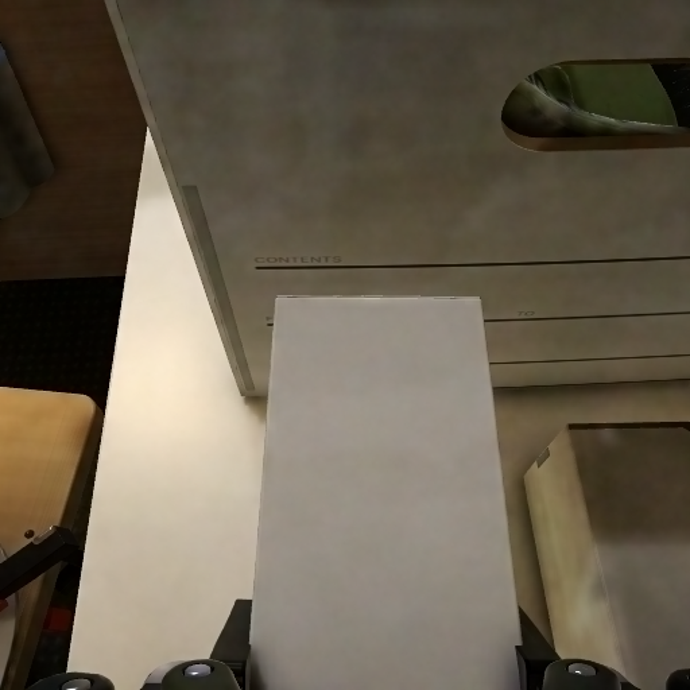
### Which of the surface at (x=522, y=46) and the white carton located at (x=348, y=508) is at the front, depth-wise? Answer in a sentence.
The white carton located at (x=348, y=508) is in front.

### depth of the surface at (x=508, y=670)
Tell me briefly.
About 0.122 m.

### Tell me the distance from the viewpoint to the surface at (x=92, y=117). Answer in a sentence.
It's roughly 0.877 m from the lens.

